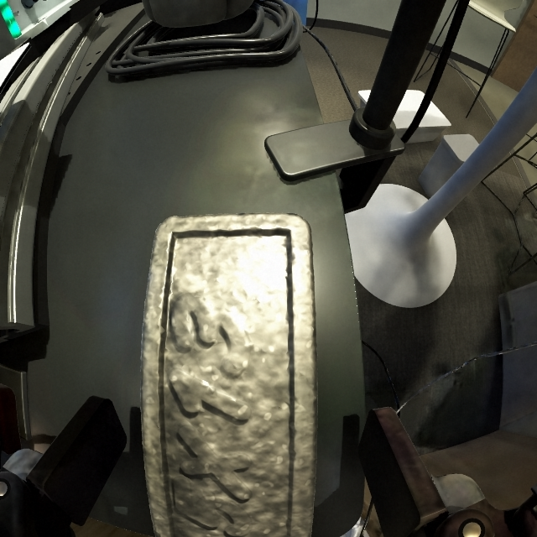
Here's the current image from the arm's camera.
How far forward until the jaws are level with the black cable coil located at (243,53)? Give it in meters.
Roughly 0.108 meters

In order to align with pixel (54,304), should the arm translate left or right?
Left

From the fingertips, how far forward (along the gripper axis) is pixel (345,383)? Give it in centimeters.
Roughly 1.7 centimeters

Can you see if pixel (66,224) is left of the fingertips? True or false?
True

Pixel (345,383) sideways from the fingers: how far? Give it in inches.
Right: 1.6 inches

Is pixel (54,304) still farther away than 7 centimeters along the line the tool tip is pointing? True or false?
False

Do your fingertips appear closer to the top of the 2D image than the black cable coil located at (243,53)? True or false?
False

